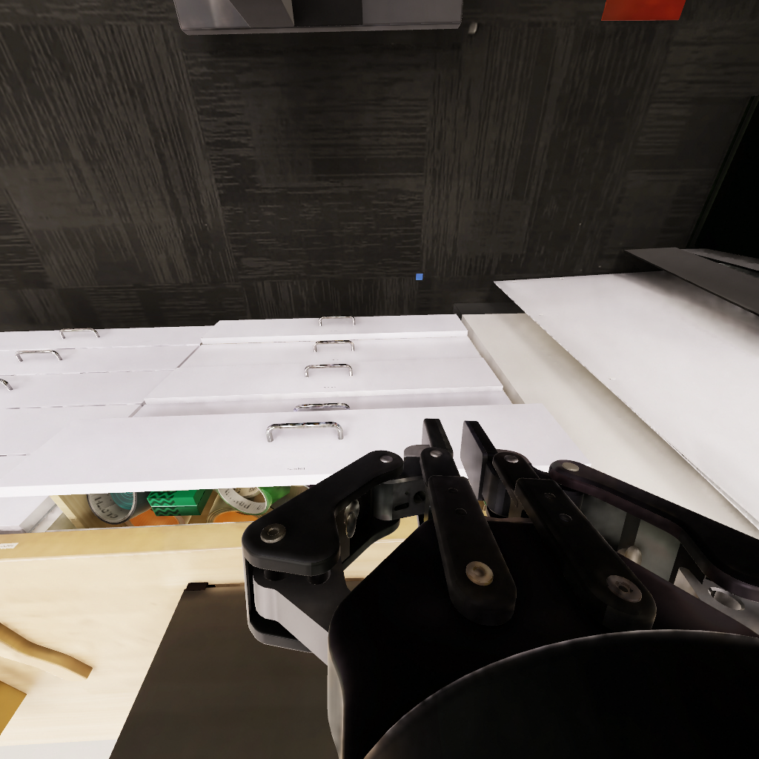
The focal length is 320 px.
**Give me the side offset to the spot at pixel (305, 438), measured from the fingertips.
(a) 0.155 meters left
(b) 0.155 meters right**
a

**Which direction along each gripper axis, and how far, to get the fingertips on the spot at pixel (244, 748)?
(a) 0.170 meters right, then 0.354 meters up, then 0.056 meters forward
(b) 0.170 meters left, then 0.354 meters down, then 0.056 meters forward
(c) 0.170 meters left, then 0.354 meters up, then 0.056 meters forward
(d) 0.170 meters right, then 0.354 meters down, then 0.056 meters forward**
b

**How far off are the gripper fingertips from the spot at pixel (190, 456)?
(a) 0.657 meters
(b) 0.410 meters**
b

**Is the spot at pixel (305, 438) beyond where the jaws end up after a 0.1 meters advance along their pointing direction?
(a) No
(b) Yes**
b

